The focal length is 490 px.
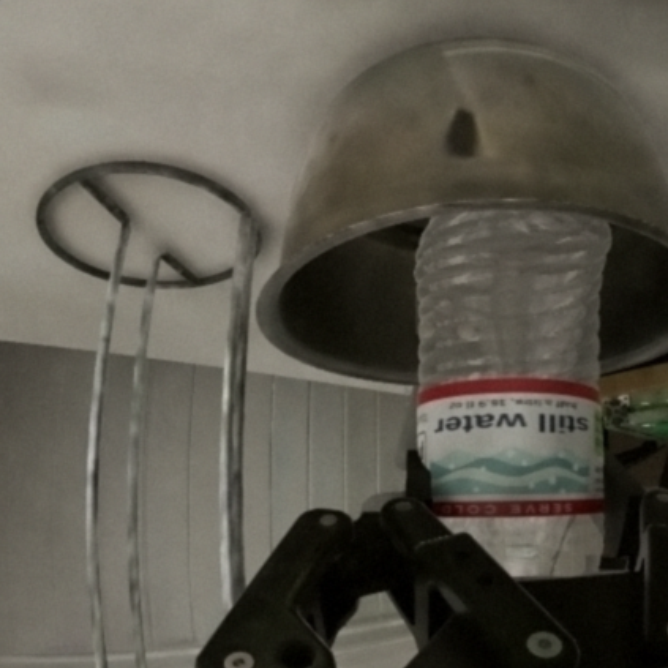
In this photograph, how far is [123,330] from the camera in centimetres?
39.3

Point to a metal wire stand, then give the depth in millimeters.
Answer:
(237, 354), 210 millimeters

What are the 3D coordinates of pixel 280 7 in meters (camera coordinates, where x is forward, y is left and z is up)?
(0.129, 0.021, 0.102)

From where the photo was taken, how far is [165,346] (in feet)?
1.425

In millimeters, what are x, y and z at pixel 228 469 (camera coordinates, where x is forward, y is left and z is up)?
(189, 44, -53)

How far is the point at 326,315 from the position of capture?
0.206 metres

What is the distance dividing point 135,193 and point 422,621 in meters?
0.218

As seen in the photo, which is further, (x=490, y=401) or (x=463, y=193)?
(x=490, y=401)

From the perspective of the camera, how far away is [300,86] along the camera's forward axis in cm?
16.2

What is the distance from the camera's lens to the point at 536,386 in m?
0.127

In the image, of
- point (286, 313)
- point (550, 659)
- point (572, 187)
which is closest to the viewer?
point (550, 659)

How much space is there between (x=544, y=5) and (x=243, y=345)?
0.176m

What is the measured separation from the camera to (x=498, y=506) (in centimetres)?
11.6

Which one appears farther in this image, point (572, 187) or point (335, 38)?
point (335, 38)

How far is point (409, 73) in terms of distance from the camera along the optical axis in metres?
0.125

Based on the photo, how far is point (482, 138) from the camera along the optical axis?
0.103m

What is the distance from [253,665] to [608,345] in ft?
0.616

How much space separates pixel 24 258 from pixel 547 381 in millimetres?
298
